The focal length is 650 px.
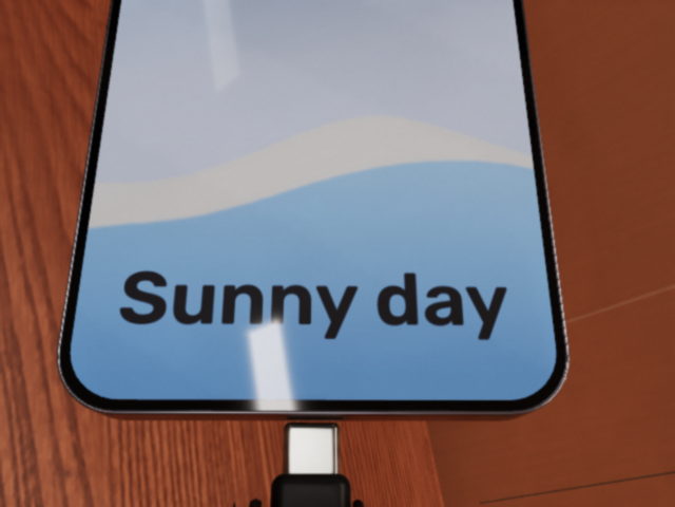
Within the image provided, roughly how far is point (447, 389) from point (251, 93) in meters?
0.059

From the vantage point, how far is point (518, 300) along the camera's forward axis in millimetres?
100

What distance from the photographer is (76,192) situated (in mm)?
353

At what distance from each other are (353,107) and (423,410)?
0.052 meters

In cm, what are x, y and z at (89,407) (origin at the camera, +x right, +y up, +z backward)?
(-3.5, -2.2, -9.3)

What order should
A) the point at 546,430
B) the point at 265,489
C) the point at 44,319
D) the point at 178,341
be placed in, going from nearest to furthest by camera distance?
the point at 178,341 < the point at 44,319 < the point at 265,489 < the point at 546,430

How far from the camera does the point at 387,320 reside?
98 millimetres

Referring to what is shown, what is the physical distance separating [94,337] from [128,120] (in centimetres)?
3.7

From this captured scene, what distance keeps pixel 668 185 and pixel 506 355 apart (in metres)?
0.345

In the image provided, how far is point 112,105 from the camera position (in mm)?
110

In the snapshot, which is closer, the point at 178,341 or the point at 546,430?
the point at 178,341

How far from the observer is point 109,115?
0.360 ft

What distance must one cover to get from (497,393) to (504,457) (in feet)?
1.232

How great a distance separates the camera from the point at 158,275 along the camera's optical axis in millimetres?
100

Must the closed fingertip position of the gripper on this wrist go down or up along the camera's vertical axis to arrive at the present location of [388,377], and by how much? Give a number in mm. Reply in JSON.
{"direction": "up", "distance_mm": 21}

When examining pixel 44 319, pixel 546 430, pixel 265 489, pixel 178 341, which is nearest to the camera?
pixel 178 341

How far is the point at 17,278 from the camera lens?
31.3cm

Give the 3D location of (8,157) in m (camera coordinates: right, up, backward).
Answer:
(-0.168, 0.049, -0.334)

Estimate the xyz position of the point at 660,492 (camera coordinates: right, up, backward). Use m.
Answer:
(0.183, -0.135, -0.369)

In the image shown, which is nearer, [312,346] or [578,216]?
[312,346]

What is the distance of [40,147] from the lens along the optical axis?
1.144 feet

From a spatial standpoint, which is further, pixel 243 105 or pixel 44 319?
pixel 44 319

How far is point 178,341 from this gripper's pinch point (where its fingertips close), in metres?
0.034

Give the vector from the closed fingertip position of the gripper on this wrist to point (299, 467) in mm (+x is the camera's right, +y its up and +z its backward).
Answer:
(-1, 9, -3)

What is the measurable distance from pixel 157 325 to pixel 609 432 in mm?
366

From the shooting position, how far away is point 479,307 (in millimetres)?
99

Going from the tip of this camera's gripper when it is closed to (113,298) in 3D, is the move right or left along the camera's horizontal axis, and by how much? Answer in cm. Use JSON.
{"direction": "left", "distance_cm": 3.0}
